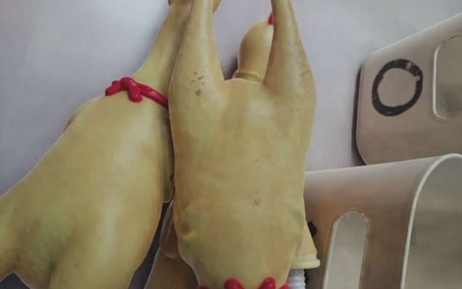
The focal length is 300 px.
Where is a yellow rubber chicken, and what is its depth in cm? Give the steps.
Pixel: (230, 123)
Endpoints: (173, 144), (309, 144)
Size in pixels = 309 − 173 = 136 px
True size ≈ 7.6 cm
Distance = focal length × true size ÷ size in pixels = 300 × 7.6 ÷ 136 = 16.8 cm
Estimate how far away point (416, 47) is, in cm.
30.9
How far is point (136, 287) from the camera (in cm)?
22.8
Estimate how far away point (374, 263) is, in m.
0.17
